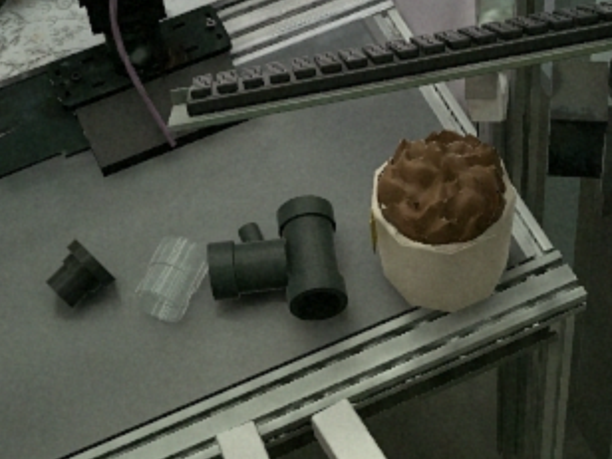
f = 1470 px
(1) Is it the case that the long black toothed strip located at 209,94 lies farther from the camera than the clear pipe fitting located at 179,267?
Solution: No.
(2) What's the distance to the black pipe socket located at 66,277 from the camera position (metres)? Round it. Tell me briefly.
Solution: Approximately 1.5m.
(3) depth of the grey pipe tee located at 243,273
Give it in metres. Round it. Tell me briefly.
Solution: It's about 1.4m away.
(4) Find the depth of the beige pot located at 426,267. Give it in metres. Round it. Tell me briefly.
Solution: Its depth is about 1.4m.
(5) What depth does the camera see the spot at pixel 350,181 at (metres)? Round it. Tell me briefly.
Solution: Close to 1.5m.
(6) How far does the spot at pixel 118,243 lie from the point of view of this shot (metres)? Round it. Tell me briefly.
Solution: I'd estimate 1.5m.
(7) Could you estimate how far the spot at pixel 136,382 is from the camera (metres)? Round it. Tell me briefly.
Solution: It's roughly 1.4m from the lens.
